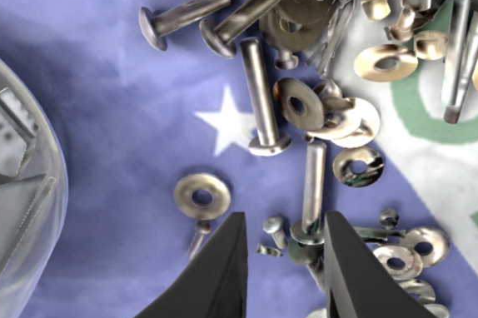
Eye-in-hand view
Need the left-right offset of the bolt at (x=316, y=158) wrt the fingertips. Measure in centimeters. Number only. Count right as positive. -> +0.9
Measure how far the surface at (x=387, y=245) is from the gripper's fingertips. Measure in centimeters. Number only. -> 6.8
Compute the distance along the gripper's forward axis from the finger tips to the bolt at (x=316, y=158). Measure in centimeters. Number only. -> 4.1
